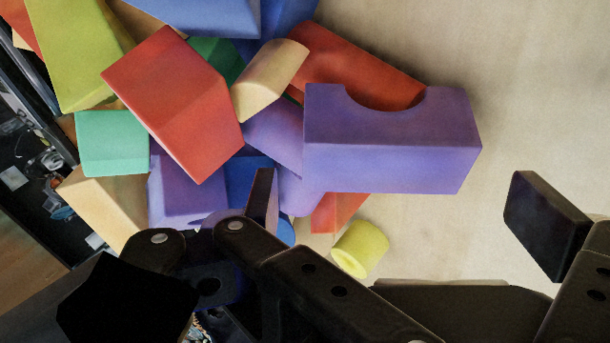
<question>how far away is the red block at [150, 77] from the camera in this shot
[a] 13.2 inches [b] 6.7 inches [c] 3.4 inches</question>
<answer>b</answer>
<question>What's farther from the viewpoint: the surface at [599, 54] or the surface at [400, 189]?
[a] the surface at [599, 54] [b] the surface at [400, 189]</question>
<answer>b</answer>
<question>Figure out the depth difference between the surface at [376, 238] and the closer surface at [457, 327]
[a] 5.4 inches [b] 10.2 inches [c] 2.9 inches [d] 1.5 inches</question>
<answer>b</answer>
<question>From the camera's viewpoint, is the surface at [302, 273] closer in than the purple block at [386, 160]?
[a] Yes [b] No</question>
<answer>a</answer>
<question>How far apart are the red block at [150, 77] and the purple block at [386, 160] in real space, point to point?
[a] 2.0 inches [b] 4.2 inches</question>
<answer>b</answer>
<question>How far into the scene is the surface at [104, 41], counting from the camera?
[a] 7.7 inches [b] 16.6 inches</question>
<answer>a</answer>
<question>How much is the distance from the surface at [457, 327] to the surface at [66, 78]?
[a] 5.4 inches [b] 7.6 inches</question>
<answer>b</answer>
